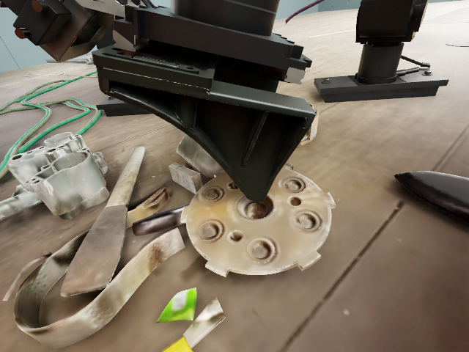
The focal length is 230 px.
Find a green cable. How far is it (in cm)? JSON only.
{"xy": [33, 130], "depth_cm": 47.1}
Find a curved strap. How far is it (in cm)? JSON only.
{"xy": [34, 294], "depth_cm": 17.1}
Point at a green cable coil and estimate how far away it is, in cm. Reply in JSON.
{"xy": [84, 106], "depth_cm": 57.6}
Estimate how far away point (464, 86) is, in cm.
43.0
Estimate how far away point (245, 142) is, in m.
0.138
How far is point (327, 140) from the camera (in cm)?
32.6
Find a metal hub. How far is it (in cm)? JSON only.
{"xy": [213, 227], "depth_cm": 16.7}
